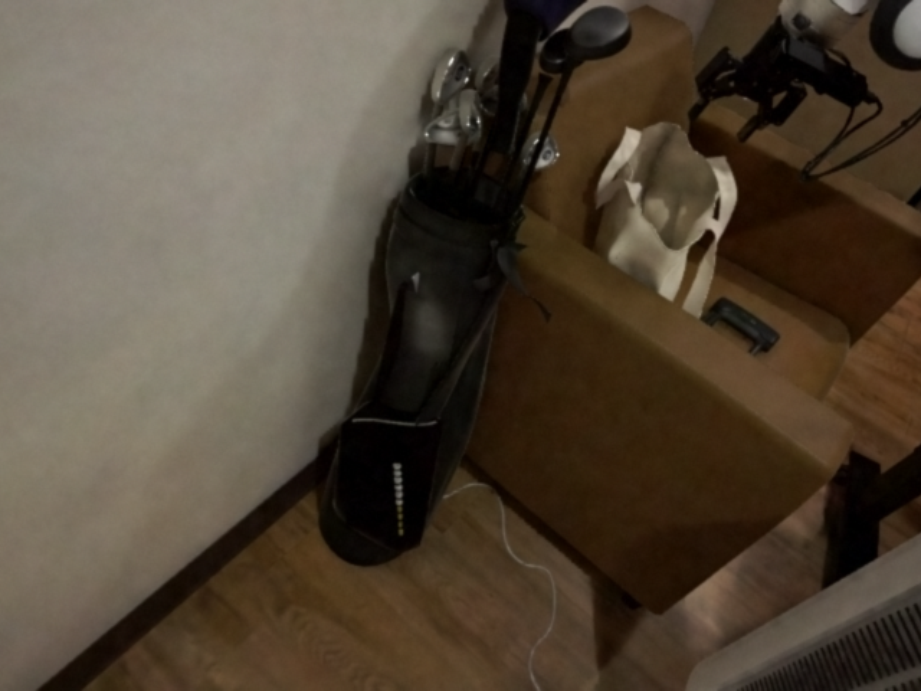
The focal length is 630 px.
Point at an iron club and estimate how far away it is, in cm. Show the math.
Position in the image: (448, 65)
Opposite edges: (437, 117), (460, 49)
Apparent size = √((460 − 437)² + (117 − 49)²) = 72 px
Physical size ≈ 10.3 cm
Distance from the camera = focal length × physical size ÷ apparent size = 630 × 10.3 ÷ 72 = 90.1 cm
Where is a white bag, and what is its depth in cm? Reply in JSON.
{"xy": [662, 183], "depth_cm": 121.8}
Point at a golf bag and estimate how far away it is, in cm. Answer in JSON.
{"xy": [383, 487], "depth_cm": 114.4}
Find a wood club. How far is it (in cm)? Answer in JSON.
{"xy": [600, 38], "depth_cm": 78.3}
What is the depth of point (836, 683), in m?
0.664
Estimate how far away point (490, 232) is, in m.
0.865
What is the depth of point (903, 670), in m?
0.587
